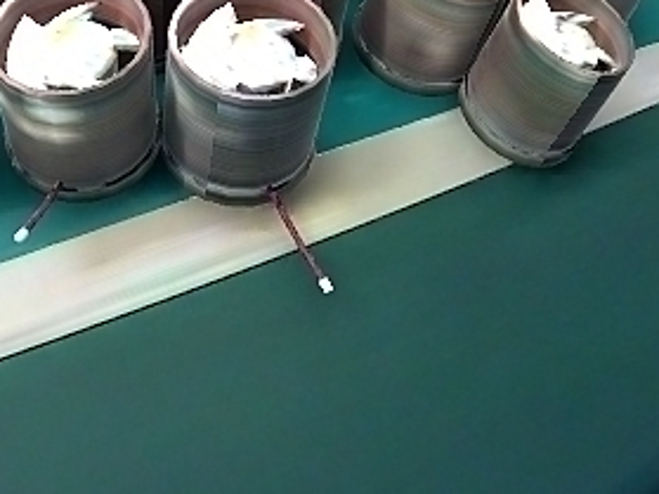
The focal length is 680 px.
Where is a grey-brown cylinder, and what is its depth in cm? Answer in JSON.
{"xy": [76, 114], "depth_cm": 21.1}
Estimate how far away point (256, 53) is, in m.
0.230
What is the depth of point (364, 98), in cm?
29.4
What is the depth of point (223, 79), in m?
0.224
